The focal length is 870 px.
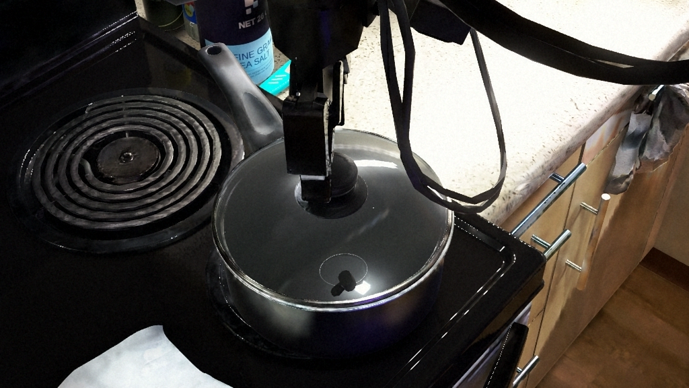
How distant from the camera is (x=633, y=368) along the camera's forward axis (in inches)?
69.32

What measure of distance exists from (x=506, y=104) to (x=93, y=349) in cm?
53.6

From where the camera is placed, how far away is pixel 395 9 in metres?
0.394

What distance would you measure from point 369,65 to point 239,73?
0.285 meters

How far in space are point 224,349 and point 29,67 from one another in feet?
1.419

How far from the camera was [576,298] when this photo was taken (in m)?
1.508

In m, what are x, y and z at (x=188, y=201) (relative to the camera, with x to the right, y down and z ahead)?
(-0.147, 0.007, 0.824)

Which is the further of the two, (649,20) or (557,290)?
(557,290)

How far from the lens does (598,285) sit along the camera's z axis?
5.230 feet

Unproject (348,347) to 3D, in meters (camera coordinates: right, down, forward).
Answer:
(0.003, 0.119, 0.676)

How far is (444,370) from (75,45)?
576 millimetres

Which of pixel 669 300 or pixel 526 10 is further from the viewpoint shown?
pixel 669 300

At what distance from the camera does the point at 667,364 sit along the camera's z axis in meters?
1.767

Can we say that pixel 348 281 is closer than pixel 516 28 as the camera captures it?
No

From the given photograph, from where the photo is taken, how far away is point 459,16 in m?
0.239

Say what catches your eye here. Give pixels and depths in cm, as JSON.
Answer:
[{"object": "black saucepan", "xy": [349, 341], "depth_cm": 67.0}]

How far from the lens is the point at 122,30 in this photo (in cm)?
102.0

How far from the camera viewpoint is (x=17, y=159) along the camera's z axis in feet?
2.877
